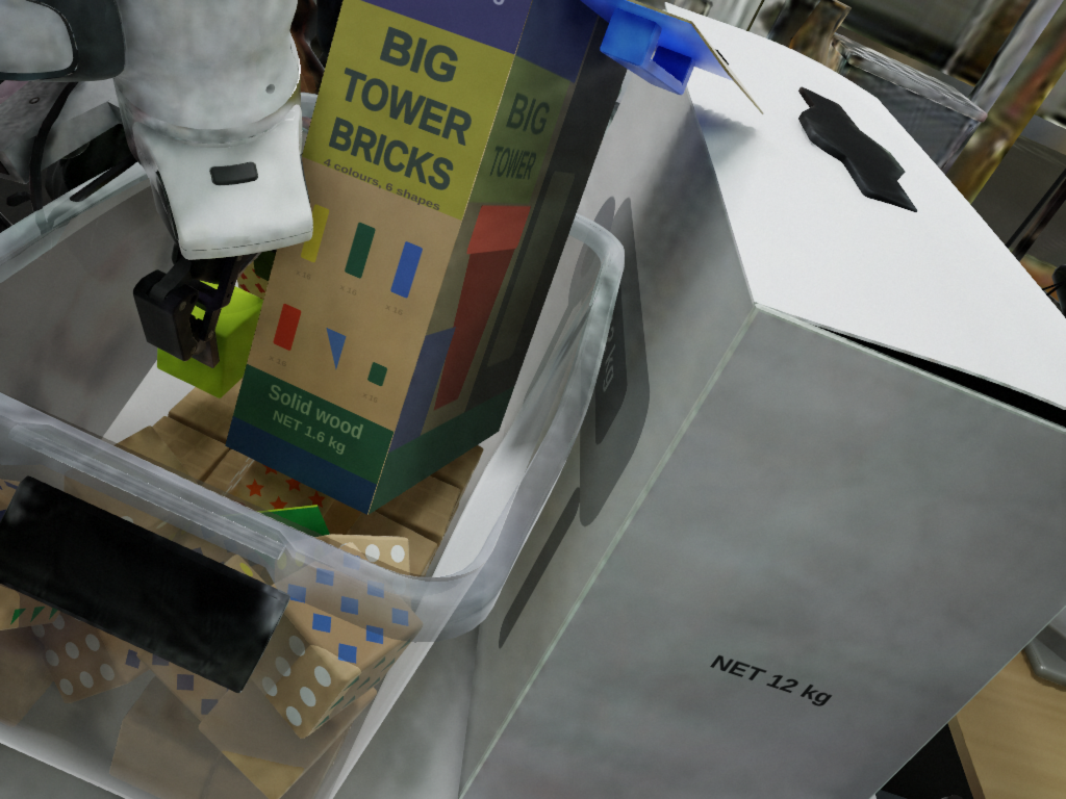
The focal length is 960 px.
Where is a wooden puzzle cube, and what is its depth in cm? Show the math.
Location: (318, 669)
Opposite edges: (289, 668), (334, 707)
Size in pixels = sqrt((334 - 289)**2 + (707 - 668)**2) = 60 px
True size ~ 2.7 cm
Depth = focal length * true size / size in pixels = 960 * 2.7 / 60 = 43.2 cm
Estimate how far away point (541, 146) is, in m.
0.559
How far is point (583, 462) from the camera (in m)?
0.607
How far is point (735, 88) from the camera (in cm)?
72.4
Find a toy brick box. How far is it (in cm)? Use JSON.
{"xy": [432, 223], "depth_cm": 49.5}
